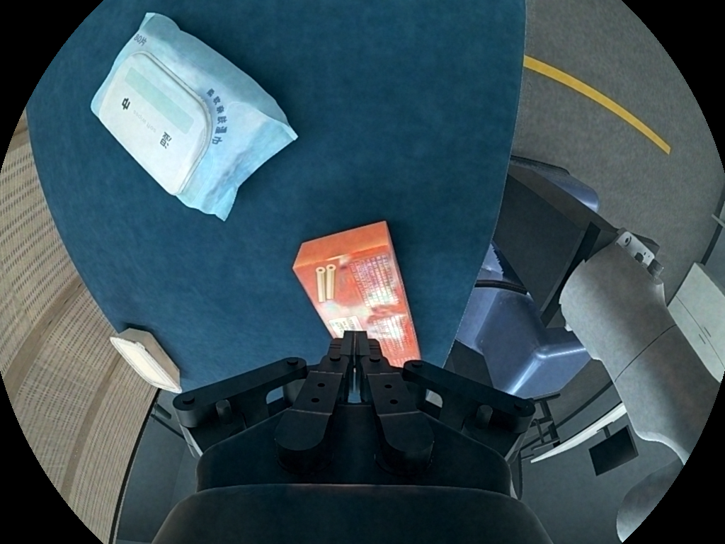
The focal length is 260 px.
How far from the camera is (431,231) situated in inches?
9.82

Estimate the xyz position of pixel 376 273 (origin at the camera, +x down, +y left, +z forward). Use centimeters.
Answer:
(0.2, -1.2, 22.8)

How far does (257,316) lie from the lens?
1.081ft

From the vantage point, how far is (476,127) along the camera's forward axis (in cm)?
18.4

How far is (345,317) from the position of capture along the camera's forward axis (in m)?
0.263

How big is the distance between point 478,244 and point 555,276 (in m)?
0.154

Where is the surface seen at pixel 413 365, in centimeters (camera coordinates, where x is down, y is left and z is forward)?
(3.9, -2.2, 10.3)

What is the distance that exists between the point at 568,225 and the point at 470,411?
320mm

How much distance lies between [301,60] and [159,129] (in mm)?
119

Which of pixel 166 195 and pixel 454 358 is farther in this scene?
pixel 454 358

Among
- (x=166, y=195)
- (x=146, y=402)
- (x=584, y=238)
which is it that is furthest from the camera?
(x=146, y=402)

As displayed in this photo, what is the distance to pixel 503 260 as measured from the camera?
1.732 feet

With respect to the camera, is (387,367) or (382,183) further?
(382,183)

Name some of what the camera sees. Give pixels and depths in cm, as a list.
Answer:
- light blue wipes pack (175, 127): 11.8 cm
- beige lidded food container (158, 352): 39.1 cm

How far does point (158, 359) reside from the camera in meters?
0.382

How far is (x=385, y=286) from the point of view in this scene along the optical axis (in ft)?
0.776

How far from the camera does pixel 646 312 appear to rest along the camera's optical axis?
15.6cm

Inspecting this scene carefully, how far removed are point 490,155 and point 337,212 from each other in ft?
0.502
